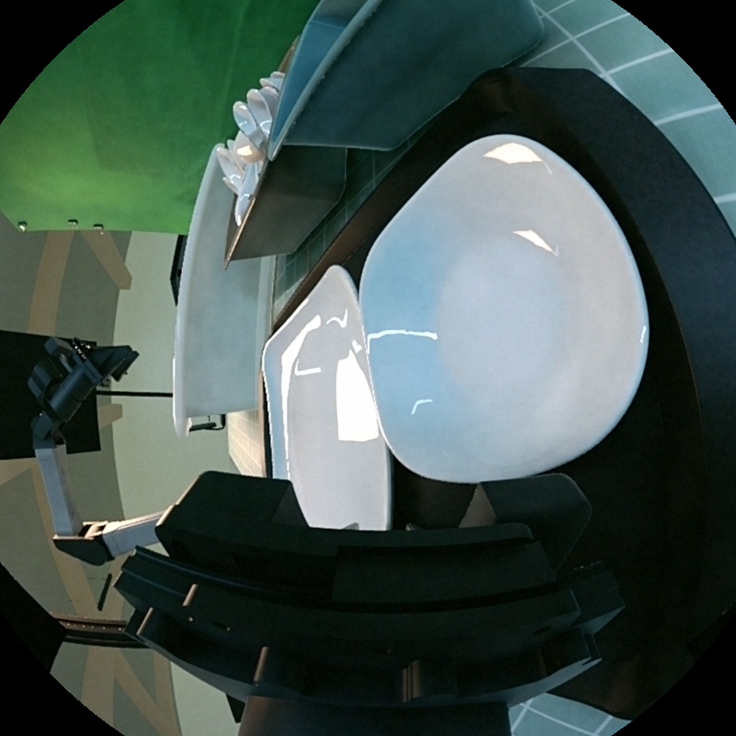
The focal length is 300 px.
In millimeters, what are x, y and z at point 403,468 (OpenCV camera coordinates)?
(21, 60, 174)

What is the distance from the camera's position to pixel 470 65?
10.5 centimetres

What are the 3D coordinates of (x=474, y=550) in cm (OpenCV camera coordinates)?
(1.5, 2.5, 3.5)

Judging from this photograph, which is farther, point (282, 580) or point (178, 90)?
point (178, 90)

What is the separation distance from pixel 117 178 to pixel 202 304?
48.2cm

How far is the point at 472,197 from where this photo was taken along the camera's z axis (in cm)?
11.2

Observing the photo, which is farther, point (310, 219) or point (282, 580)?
point (310, 219)

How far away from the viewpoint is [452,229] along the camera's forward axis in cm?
13.0

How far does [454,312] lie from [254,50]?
478 mm

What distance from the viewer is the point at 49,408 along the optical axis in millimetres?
347

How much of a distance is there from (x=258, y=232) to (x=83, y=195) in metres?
0.69

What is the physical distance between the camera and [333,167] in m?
0.25

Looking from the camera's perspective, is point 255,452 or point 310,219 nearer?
point 310,219

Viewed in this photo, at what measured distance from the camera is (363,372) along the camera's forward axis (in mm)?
200

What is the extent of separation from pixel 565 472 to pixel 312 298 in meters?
0.22

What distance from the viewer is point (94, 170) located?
0.38m

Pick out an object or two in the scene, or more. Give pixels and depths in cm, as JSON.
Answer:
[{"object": "white dish", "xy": [471, 292], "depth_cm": 13.1}, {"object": "white spoon", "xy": [250, 151], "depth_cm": 19.4}]

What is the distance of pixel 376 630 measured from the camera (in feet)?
0.08
